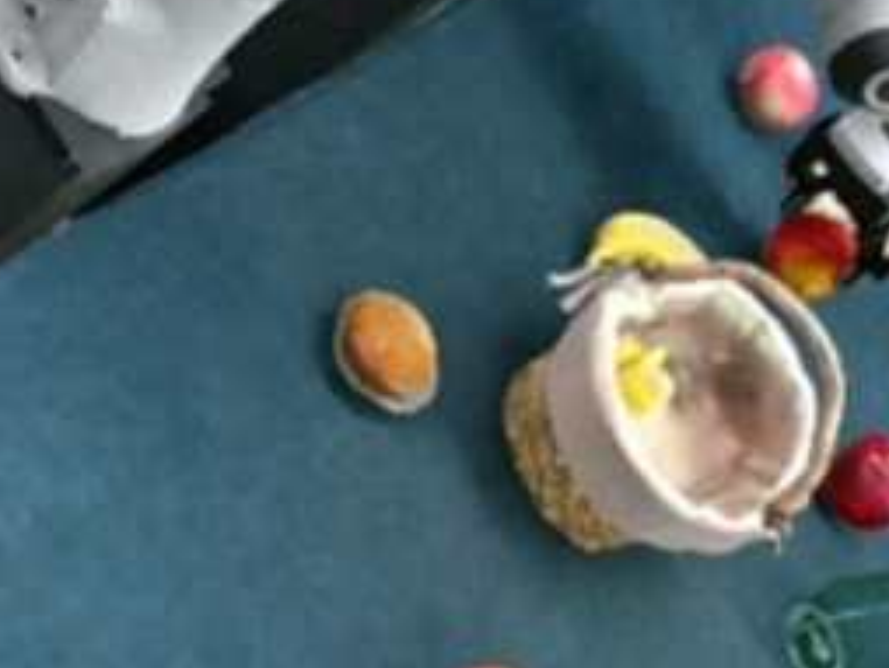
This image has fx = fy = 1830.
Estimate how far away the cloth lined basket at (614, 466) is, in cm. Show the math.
Physical size ~ 23.7 cm
Edge pixels: (504, 403), (842, 403)
Size in the image = 842 - 504 = 338 px
Depth = focal length * physical size / size in the image = 1830 * 23.7 / 338 = 128.3 cm
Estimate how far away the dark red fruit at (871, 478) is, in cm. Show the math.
Physical size ~ 8.2 cm
Edge pixels: (871, 433), (871, 530)
Size in the image = 530 - 433 = 97 px
Depth = focal length * physical size / size in the image = 1830 * 8.2 / 97 = 154.7 cm
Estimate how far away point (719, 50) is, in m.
1.708
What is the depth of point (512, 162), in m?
1.452
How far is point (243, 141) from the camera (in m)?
1.270
